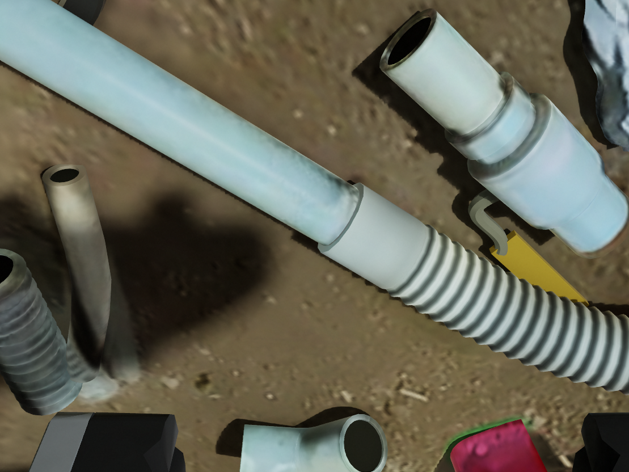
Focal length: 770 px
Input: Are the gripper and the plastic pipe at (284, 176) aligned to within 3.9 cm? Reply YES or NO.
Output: NO
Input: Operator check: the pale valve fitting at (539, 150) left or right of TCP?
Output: right
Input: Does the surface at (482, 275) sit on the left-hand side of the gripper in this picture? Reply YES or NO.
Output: NO
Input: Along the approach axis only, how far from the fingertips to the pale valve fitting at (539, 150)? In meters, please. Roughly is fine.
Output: 0.19 m ahead.
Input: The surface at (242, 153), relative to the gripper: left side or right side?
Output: I'm going with left.
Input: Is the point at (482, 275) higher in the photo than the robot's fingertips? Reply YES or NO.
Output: YES.
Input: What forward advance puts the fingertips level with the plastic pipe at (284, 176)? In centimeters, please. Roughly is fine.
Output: 19 cm in the pointing direction.
